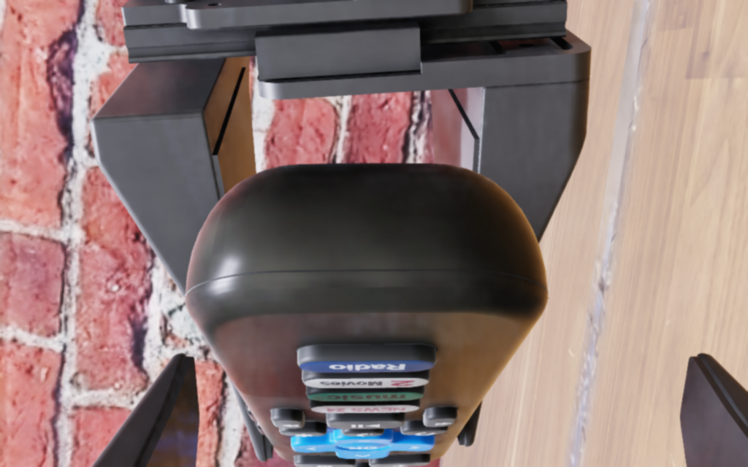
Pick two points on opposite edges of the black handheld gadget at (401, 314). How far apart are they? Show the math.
Actual size ~ 3.9 cm
Edges: (189, 314), (541, 314)
Apparent size = 541 - 189 = 352 px
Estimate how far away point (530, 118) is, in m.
0.161
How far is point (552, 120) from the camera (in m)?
0.162
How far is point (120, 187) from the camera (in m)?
0.162
